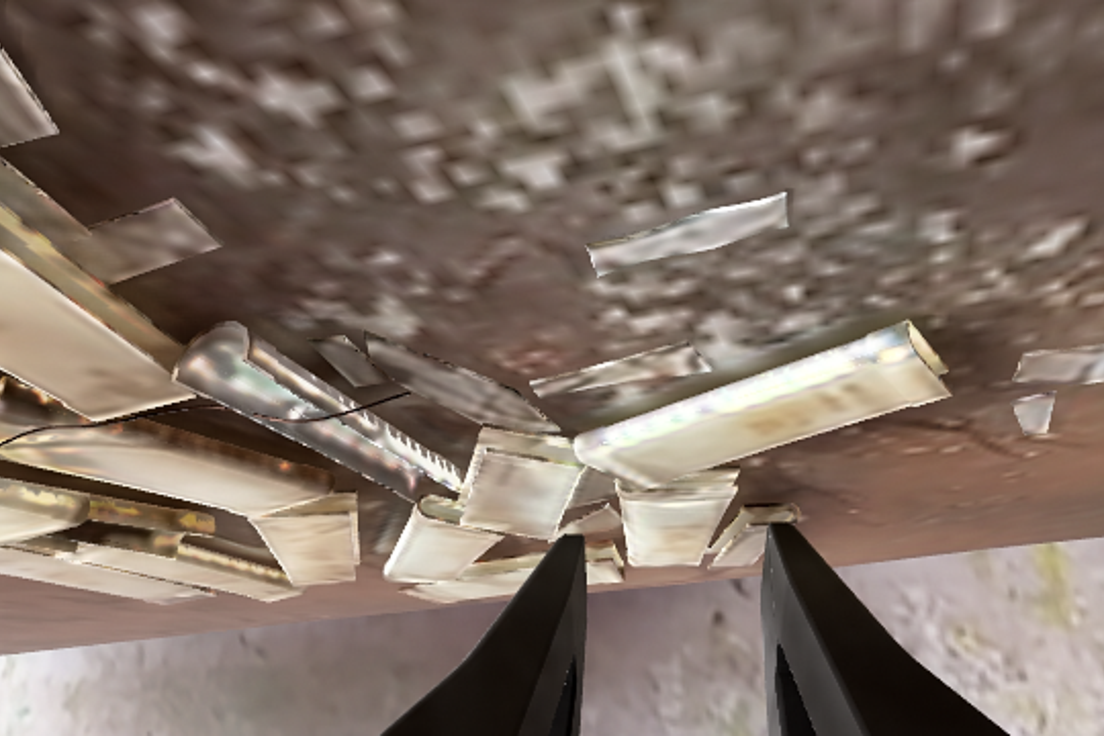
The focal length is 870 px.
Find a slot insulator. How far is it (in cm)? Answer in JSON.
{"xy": [753, 426], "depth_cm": 9.0}
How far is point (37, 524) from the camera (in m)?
0.094
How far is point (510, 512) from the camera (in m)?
0.114
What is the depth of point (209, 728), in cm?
26.6
